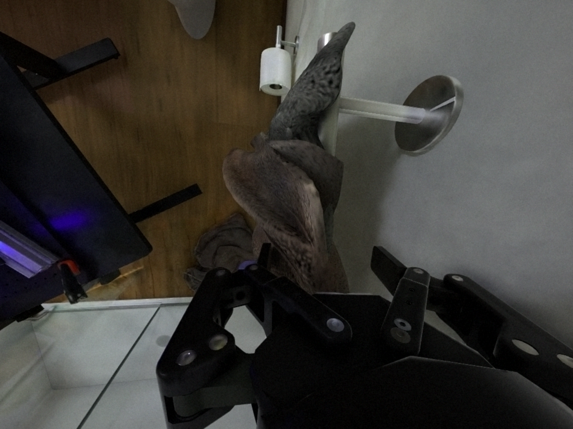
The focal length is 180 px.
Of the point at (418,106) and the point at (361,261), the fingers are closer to the point at (361,261).
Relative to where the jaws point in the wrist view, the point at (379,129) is 113 millimeters up.
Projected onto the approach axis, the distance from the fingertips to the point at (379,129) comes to 65 millimeters.
